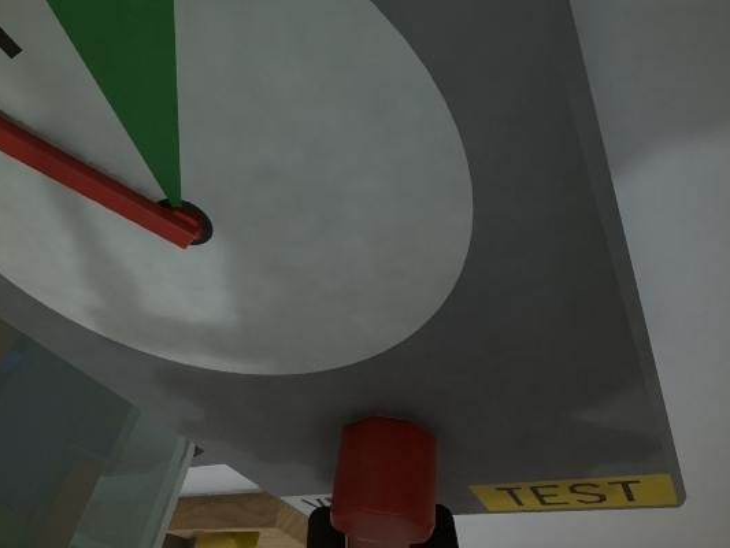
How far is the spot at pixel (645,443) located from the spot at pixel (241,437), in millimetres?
80
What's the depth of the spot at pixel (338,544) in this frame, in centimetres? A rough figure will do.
10
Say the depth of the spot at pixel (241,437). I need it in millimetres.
111
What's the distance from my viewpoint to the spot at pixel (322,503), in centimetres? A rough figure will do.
14
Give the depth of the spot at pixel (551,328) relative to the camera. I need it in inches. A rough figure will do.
3
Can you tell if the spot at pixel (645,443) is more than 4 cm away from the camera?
yes
